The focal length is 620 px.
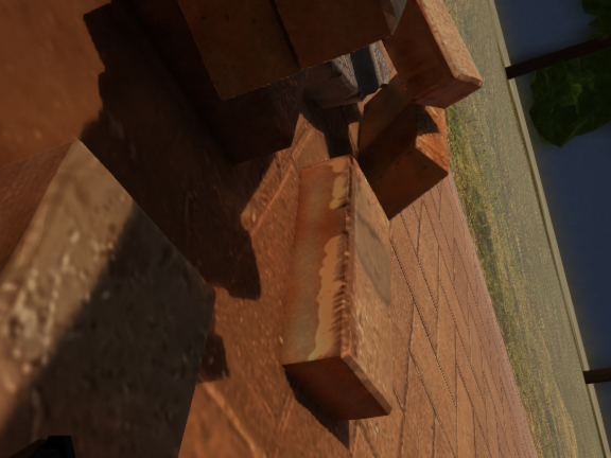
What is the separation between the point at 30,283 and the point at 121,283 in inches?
1.60

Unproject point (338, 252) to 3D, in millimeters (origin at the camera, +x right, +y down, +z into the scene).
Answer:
(25, 18, 467)

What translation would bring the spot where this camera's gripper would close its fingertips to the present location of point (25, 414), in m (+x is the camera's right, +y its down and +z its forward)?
(-0.082, 0.015, 0.077)

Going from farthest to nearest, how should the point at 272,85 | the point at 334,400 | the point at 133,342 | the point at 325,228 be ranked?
the point at 325,228
the point at 334,400
the point at 272,85
the point at 133,342

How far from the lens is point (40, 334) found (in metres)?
0.183

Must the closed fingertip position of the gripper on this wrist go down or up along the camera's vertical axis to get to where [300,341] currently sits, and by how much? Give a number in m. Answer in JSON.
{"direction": "down", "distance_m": 0.042}

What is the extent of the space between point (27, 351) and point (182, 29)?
238 mm

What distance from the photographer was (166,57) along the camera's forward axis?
0.375m

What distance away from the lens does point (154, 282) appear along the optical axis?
238mm

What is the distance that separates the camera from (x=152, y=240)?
0.243 meters

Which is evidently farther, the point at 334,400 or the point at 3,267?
the point at 334,400

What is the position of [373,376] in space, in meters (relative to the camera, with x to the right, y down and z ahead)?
(0.050, 0.107, 0.447)

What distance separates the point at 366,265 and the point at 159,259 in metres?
0.271

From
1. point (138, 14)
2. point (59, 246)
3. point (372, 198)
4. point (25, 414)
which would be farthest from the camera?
point (372, 198)

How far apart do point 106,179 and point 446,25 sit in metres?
0.473

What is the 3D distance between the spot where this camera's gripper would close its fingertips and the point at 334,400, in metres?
0.374

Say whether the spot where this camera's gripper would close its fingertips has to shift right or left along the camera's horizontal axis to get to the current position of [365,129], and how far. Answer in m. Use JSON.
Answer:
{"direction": "right", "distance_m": 0.069}

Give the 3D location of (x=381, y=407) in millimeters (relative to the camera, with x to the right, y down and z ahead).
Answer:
(57, 134, 462)

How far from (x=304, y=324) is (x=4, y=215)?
26.2 centimetres

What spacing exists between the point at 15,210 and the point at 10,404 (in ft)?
0.219

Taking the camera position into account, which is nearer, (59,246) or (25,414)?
(25,414)

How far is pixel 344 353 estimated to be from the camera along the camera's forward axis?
41.0 centimetres

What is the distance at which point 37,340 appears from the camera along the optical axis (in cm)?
18.1

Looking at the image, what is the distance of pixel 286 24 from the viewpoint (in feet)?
0.951

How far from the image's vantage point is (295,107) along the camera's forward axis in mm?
428

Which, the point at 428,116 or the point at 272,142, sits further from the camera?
the point at 428,116

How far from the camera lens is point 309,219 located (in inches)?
19.84
